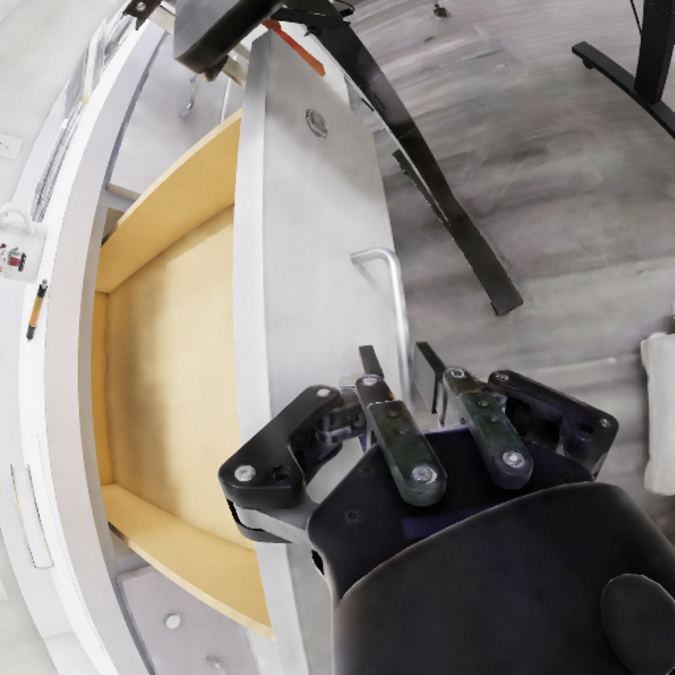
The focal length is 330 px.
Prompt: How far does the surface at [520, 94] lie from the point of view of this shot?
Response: 77.2 centimeters.

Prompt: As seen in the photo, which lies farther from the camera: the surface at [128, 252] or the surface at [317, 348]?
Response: The surface at [128, 252].

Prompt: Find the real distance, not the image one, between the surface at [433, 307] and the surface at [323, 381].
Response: 81.1 centimeters.

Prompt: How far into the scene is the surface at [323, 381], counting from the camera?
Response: 15.5 centimeters.

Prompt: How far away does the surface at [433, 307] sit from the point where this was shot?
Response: 90.9 centimeters.

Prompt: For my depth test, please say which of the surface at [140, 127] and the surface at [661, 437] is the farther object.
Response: The surface at [661, 437].

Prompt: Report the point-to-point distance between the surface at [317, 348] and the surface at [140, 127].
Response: 43.7 centimeters.

